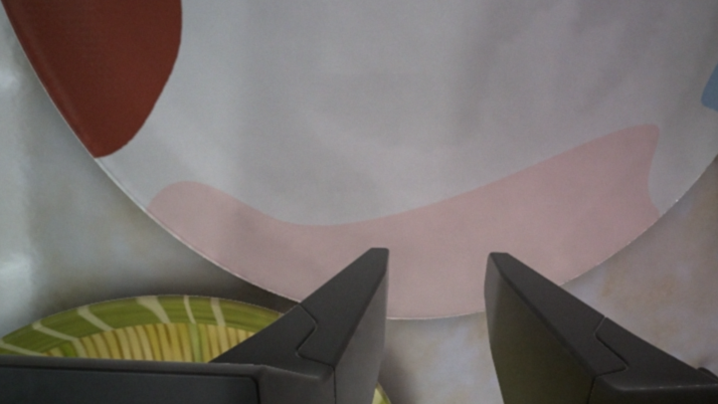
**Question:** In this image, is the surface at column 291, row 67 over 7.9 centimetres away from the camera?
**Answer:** yep

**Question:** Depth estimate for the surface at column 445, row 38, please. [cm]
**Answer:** 16.2 centimetres

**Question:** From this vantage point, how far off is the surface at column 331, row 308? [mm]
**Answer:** 75 millimetres

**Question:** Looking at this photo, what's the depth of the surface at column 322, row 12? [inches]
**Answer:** 6.1 inches

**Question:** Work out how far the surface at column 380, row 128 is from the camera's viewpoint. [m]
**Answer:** 0.167 metres

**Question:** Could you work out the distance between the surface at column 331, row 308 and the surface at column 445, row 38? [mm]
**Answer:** 115 millimetres

